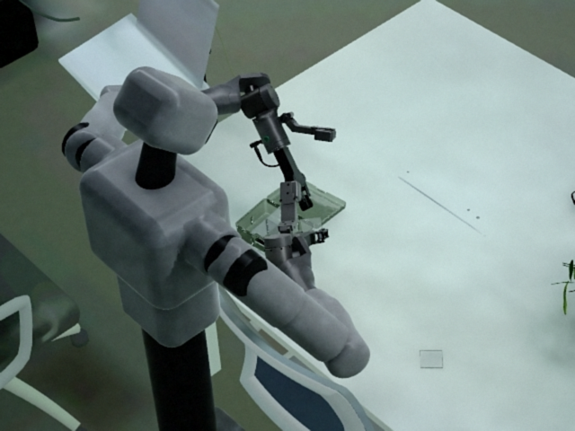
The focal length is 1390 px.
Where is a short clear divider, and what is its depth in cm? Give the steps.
Location: (429, 356)
Edge pixels: (420, 359), (442, 359)
Size in the image = 442 - 420 = 22 px
Actual size ≈ 4.9 cm
Depth = focal length × actual size / size in the image = 1390 × 4.9 / 22 = 309.6 cm
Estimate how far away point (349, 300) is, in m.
3.153
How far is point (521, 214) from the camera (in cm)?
332.6
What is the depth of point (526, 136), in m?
3.523
